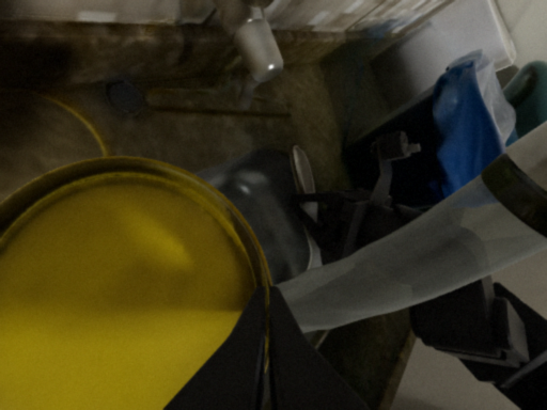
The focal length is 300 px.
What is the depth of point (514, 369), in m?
0.341
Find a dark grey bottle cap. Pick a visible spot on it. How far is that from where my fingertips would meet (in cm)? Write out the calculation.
Where the fingertips would meet: pixel (267, 299), depth ≈ 10.9 cm
Dark grey bottle cap: pixel (122, 97), depth ≈ 28.3 cm
Forward = object depth − fingertip depth = 28.3 − 10.9 = 17.4 cm
Right of the fingertips ≈ -14.1 cm
Down from the fingertips ≈ -13.6 cm
Total distance = √(forward² + right² + down²) = √(17.4² + (-14.1)² + (-13.6)²) = 26.2 cm
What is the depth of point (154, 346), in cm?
11.0
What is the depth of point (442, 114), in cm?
40.3
